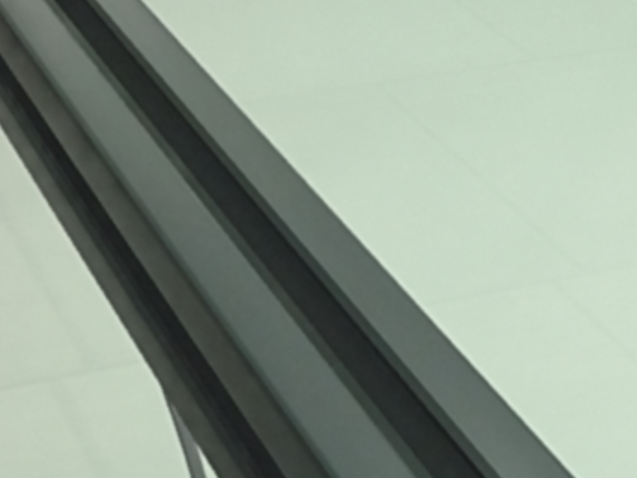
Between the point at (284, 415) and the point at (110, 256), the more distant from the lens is the point at (110, 256).
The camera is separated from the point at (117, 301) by 20 centimetres.
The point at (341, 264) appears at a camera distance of 18 centimetres.
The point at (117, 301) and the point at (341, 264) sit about 4 centimetres from each other.
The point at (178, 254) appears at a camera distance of 18 centimetres.
